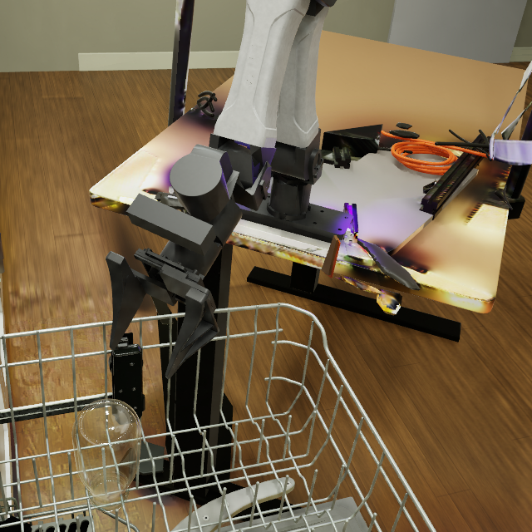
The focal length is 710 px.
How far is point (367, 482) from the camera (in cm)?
170.7
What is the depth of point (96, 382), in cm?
189.5
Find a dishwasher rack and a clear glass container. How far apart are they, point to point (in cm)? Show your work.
Dishwasher rack: at (256, 493), depth ≈ 86.2 cm
Clear glass container: at (114, 463), depth ≈ 79.2 cm
Gap across the image ≈ 16.8 cm
Depth gap = 86.2 - 79.2 = 7.0 cm
Total distance = √(gap across the image² + depth gap²) = √(16.8² + 7.0²) = 18.2 cm
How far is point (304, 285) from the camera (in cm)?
225.4
